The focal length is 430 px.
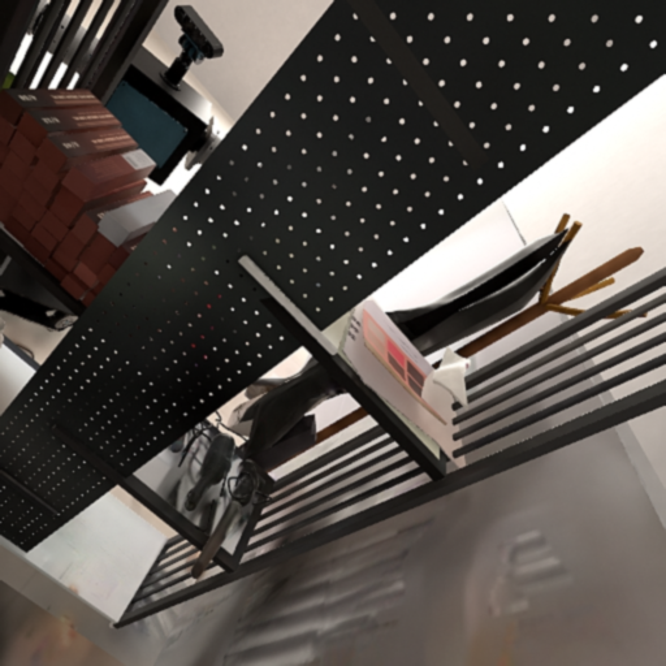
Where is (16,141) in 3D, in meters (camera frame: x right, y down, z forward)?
(-0.501, -0.303, 0.685)

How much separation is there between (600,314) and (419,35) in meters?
0.637

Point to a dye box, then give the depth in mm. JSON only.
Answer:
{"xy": [53, 121], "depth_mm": 693}

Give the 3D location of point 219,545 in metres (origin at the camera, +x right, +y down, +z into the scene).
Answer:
(-0.278, 0.520, 1.060)

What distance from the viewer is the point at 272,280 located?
2.204 feet

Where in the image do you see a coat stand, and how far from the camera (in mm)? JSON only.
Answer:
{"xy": [576, 286], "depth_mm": 1012}

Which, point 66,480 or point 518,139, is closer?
point 518,139

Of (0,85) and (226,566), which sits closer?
(0,85)

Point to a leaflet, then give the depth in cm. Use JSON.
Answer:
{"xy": [409, 366], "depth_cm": 89.0}

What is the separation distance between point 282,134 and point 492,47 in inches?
10.31

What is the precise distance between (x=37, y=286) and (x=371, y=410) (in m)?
1.452

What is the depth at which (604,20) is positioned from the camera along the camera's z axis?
443 millimetres

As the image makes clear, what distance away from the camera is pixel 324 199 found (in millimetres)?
594

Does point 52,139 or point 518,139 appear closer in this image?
point 518,139

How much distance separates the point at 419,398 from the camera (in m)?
0.804

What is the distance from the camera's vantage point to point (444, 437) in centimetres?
85.6

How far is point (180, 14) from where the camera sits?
3.909 ft

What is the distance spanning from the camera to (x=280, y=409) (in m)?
1.241

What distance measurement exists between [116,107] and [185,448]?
3.303 feet

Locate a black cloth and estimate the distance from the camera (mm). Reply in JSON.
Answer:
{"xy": [276, 411], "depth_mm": 1246}

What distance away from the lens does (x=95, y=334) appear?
808 millimetres
